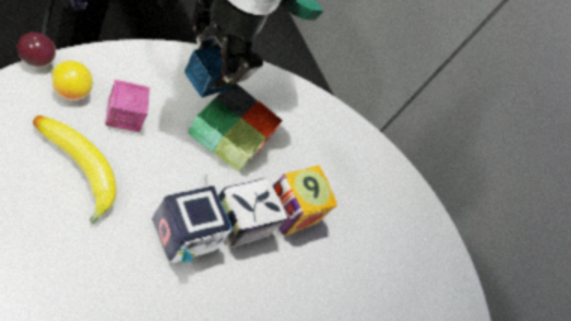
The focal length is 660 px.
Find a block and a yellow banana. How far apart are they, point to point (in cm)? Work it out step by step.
Block: pixel (188, 222), depth: about 92.3 cm
Yellow banana: pixel (66, 138), depth: about 95.3 cm
Offset in the image plane: about 22.0 cm
Depth offset = 95.3 - 92.3 = 3.0 cm
Distance = sqrt(offset in the image plane^2 + depth offset^2) = sqrt(22.0^2 + 3.0^2) = 22.2 cm
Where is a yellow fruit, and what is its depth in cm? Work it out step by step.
Location: (66, 81)
Opposite edges: (72, 60), (72, 100)
Span in the image = 100 - 60 = 40 px
Actual span: about 6.1 cm
Distance from the camera = focal length * actual span / span in the image = 660 * 6.1 / 40 = 100.6 cm
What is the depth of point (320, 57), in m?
2.351
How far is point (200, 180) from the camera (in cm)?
101.5
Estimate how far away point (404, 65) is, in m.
2.037
